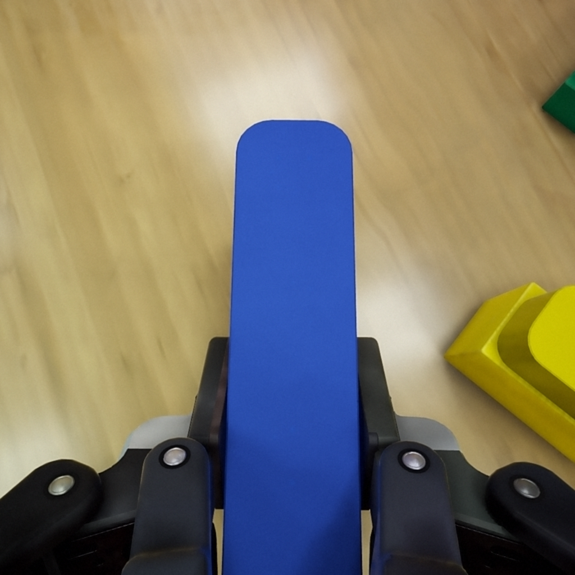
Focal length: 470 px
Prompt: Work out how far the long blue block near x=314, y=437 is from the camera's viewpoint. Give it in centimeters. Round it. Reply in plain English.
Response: The distance from the camera to the long blue block near x=314, y=437 is 10 cm.

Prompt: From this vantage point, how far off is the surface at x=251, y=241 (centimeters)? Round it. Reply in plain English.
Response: In this image, the depth of the surface at x=251, y=241 is roughly 11 cm.

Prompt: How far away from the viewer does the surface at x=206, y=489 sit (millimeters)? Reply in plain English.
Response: From the viewpoint of this photo, the surface at x=206, y=489 is 81 mm away.

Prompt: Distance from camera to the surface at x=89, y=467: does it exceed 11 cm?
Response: No

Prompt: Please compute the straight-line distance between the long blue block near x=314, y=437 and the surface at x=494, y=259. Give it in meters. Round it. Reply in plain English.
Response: The segment joining the long blue block near x=314, y=437 and the surface at x=494, y=259 has a length of 0.14 m.

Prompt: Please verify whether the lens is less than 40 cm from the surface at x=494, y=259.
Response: Yes

